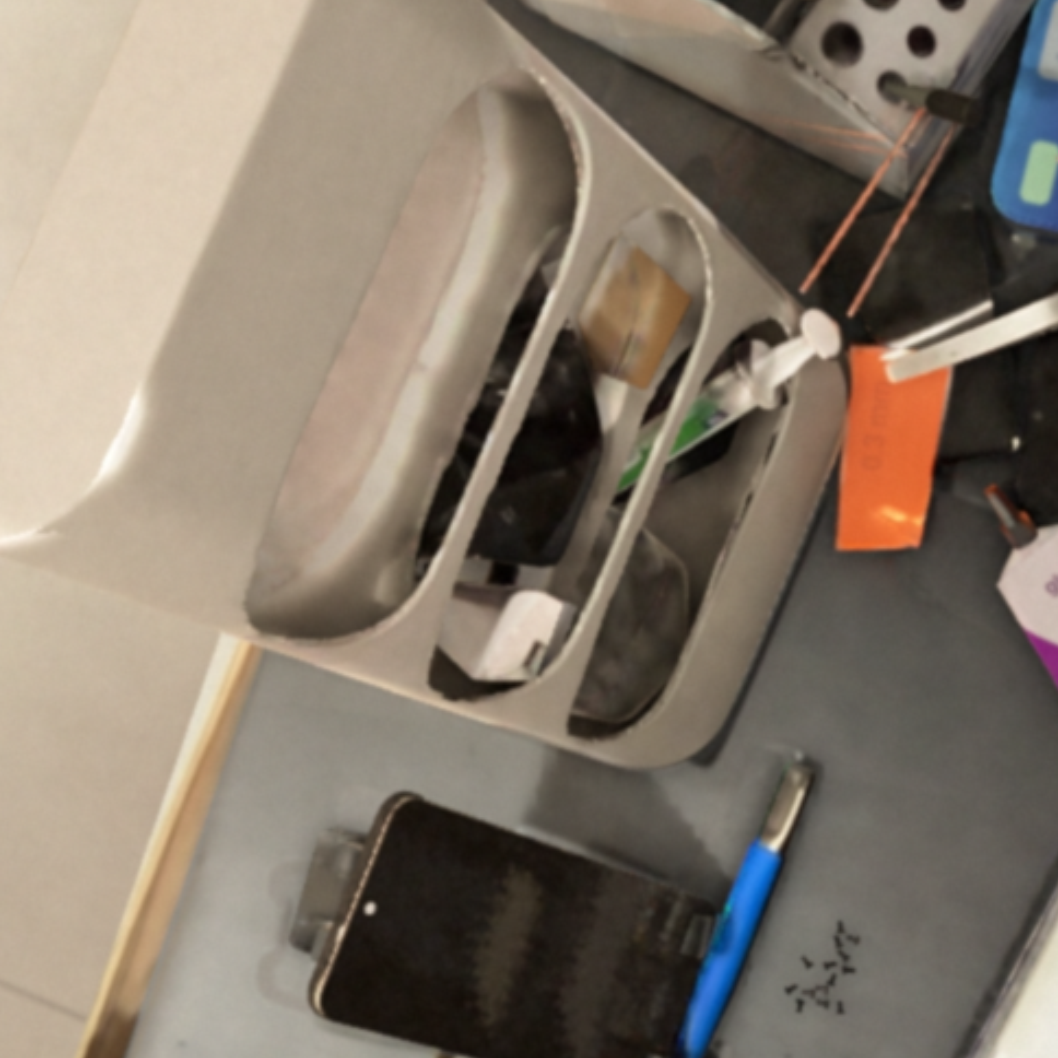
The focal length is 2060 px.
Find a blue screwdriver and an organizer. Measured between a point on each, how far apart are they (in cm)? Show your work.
Blue screwdriver: pixel (702, 1006), depth ≈ 72.8 cm
Organizer: pixel (283, 409), depth ≈ 48.0 cm
Gap across the image ≈ 26.3 cm
Depth gap = 72.8 - 48.0 = 24.8 cm
Straight-line distance = √(gap across the image² + depth gap²) = √(26.3² + 24.8²) = 36.1 cm
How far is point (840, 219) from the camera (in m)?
0.775
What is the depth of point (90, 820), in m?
1.592
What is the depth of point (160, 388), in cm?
44.3
